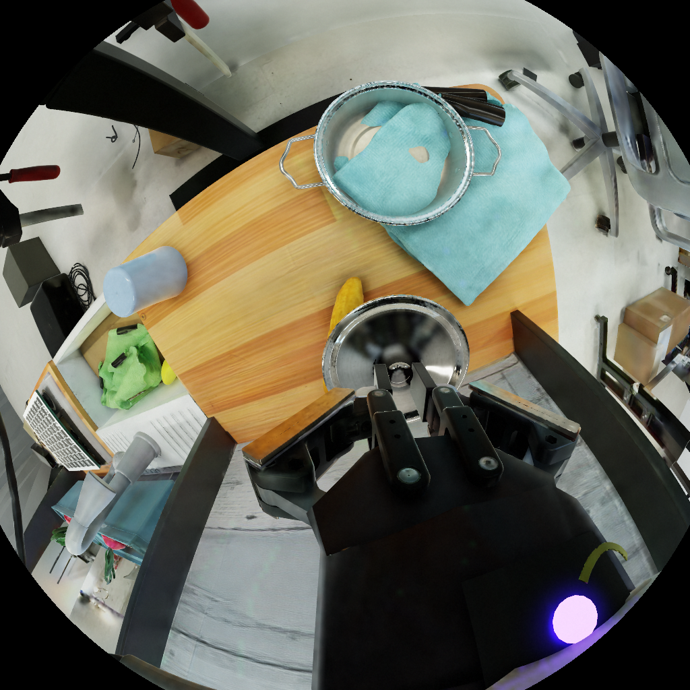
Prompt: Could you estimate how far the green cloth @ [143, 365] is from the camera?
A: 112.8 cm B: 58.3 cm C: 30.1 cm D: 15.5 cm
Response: C

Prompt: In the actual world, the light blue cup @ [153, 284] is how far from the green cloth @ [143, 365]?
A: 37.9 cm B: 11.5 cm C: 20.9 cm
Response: C

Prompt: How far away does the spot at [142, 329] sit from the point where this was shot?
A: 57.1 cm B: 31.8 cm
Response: B

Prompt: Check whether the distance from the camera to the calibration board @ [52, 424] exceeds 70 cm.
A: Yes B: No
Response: B

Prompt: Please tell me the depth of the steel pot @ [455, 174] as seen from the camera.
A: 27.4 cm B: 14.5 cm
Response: B

